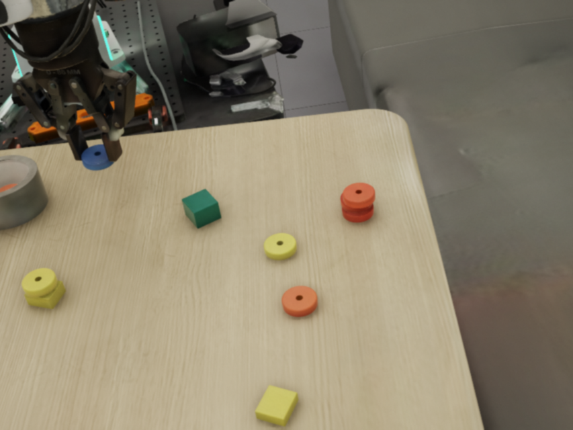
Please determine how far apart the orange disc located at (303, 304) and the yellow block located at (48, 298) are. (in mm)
276 mm
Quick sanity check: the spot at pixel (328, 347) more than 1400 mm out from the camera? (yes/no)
No
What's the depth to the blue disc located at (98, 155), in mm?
922 mm
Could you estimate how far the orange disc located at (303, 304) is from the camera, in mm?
848 mm
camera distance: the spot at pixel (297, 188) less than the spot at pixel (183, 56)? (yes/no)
Yes
